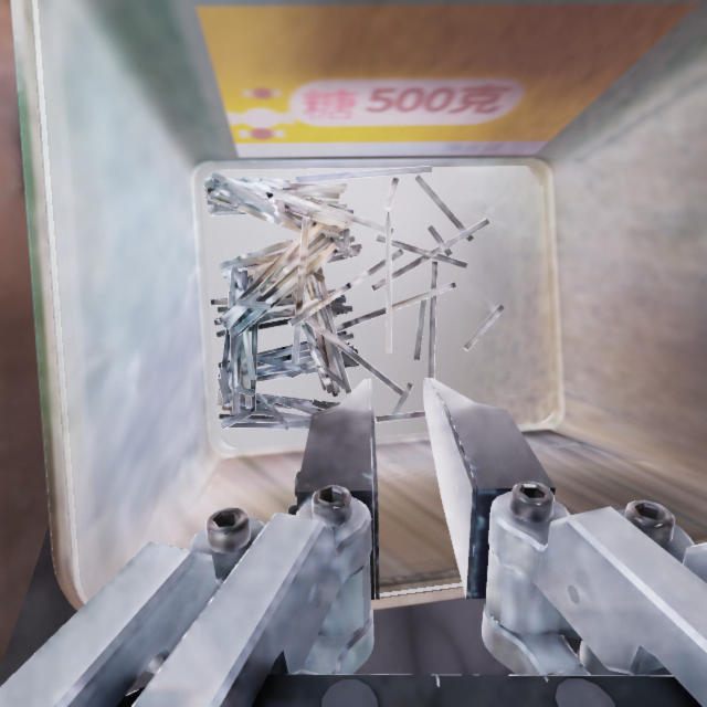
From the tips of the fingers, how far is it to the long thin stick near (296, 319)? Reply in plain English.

Around 88 millimeters, I'd say.

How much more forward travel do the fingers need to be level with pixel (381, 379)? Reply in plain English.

Approx. 86 millimeters.

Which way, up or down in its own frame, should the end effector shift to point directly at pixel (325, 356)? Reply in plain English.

It's down in the gripper's frame.

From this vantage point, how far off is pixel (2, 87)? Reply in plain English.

Around 134 millimeters.

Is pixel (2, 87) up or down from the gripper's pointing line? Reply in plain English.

It's up.

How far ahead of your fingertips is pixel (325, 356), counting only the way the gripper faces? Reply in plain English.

About 84 millimeters.

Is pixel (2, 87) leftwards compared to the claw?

Yes.

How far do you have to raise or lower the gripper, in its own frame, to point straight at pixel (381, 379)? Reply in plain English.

You'd move 33 millimeters down.

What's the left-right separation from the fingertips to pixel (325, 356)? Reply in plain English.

Close to 25 millimeters left.

